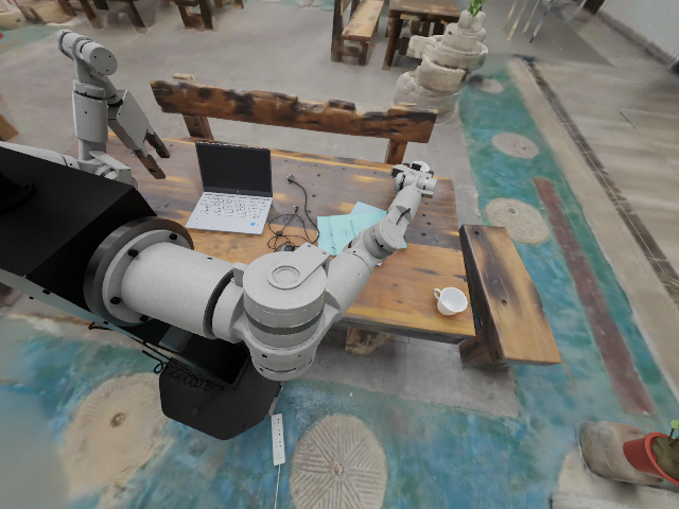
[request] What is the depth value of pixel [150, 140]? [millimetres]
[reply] 1032 mm
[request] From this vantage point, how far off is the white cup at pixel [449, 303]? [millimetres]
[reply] 941 mm
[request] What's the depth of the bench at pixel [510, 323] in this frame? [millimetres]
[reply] 1246 mm
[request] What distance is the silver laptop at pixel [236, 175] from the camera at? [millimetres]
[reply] 1156 mm
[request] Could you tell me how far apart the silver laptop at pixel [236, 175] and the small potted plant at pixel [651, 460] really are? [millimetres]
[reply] 2008 mm
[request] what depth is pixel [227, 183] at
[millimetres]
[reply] 1176 mm
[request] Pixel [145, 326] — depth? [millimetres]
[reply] 482 mm
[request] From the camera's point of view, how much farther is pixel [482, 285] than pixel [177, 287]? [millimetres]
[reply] 1011 mm
